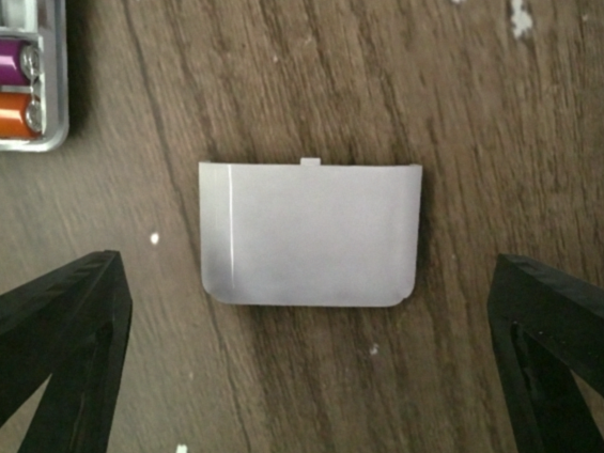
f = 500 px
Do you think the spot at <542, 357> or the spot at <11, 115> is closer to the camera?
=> spot at <542, 357>
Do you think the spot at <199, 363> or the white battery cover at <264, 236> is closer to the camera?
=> white battery cover at <264, 236>
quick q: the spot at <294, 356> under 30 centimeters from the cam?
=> Yes.
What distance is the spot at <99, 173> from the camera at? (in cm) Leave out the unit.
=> 13.0
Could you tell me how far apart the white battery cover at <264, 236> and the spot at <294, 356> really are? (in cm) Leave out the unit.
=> 4.0
